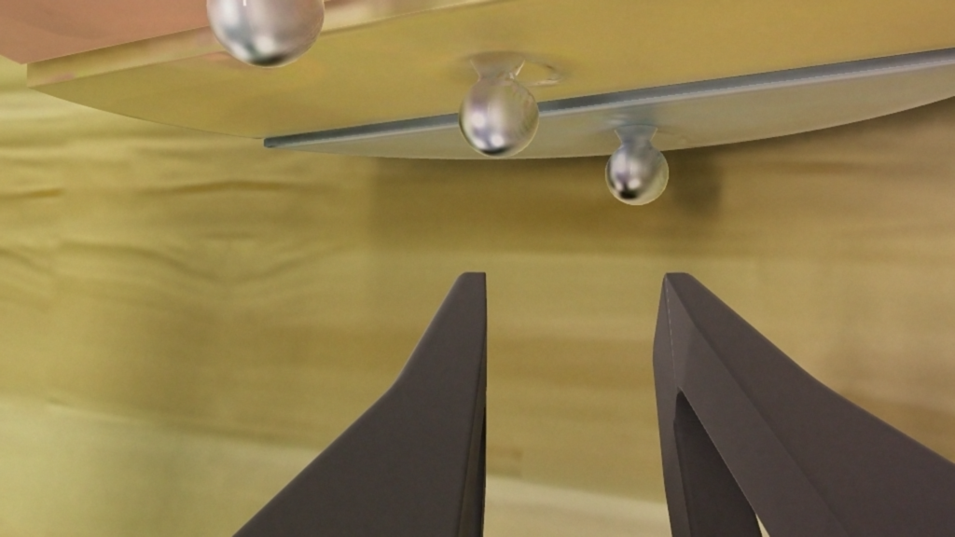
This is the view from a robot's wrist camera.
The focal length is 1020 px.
How far ahead of the fingertips is the surface at column 566, row 374, measured along the gripper's pointing direction?

Roughly 15.6 centimeters.

Robot, how far forward along the tool axis is the surface at column 297, row 349 from your fingertips?

Roughly 20.4 centimeters.

State the lateral offset of the surface at column 297, row 349 with respect to the gripper tips.

8.4 centimeters left.

need to line the fingers up with the surface at column 936, row 403, which way, left or right?

Right.

Does the TCP fall short of the surface at column 936, row 403 after 20 centimeters along its heading?

No.

